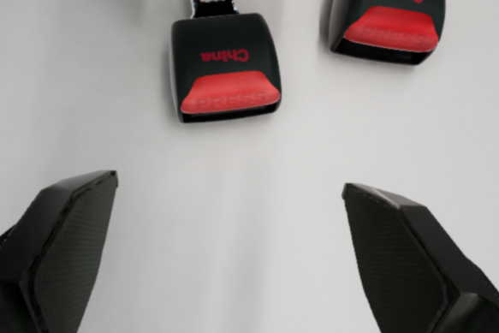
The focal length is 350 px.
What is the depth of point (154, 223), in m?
0.171
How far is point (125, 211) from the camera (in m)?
0.171
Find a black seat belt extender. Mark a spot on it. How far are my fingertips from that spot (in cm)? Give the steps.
Where the fingertips would meet: at (234, 186), depth ~ 11.1 cm
Black seat belt extender: at (210, 49), depth ~ 15.5 cm
Forward = object depth - fingertip depth = 15.5 - 11.1 = 4.4 cm
Right of the fingertips ~ -1.0 cm
Down from the fingertips ~ -6.0 cm
Distance = sqrt(forward**2 + right**2 + down**2) = sqrt(4.4**2 + (-1.0)**2 + (-6.0)**2) = 7.5 cm
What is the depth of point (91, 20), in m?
0.188
